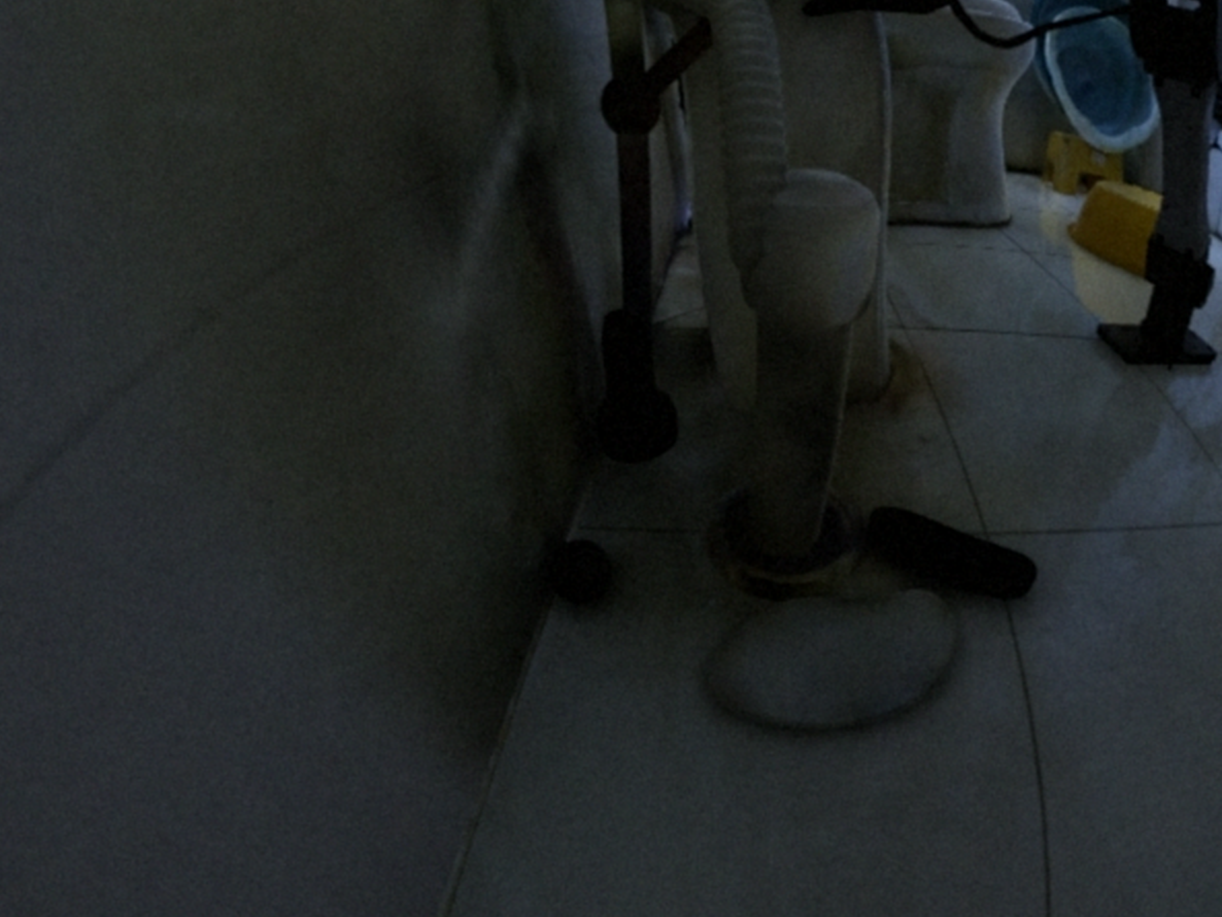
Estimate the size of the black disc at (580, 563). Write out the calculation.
Real size: about 4.1 cm
Edges: (580, 539), (580, 603)
Size in pixels = 603 - 539 = 64 px
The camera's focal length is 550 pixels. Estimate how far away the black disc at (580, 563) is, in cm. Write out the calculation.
Distance = focal length * real size / size in pixels = 550 * 4.1 / 64 = 35.2 cm
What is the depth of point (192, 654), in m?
0.106
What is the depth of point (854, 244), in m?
0.193
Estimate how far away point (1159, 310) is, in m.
0.392
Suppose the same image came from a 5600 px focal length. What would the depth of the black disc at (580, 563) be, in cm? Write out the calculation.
Distance = focal length * real size / size in pixels = 5600 * 4.1 / 64 = 358.7 cm
